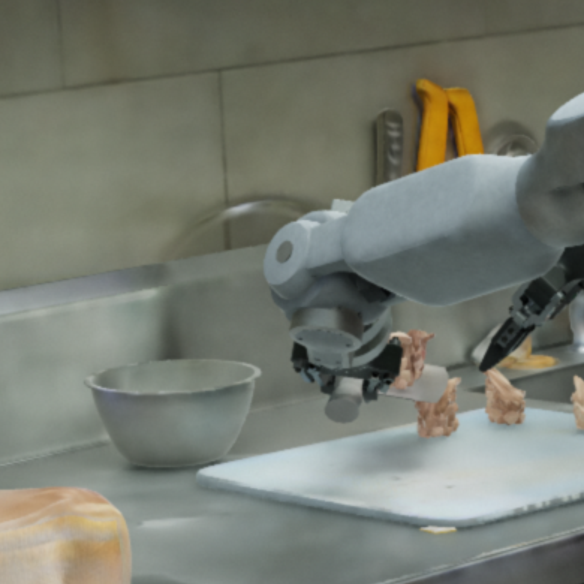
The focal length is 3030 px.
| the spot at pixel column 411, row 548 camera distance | 2.45 meters |
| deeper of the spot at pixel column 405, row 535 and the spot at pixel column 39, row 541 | The spot at pixel column 405, row 535 |
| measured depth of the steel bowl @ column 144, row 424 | 2.81 meters |
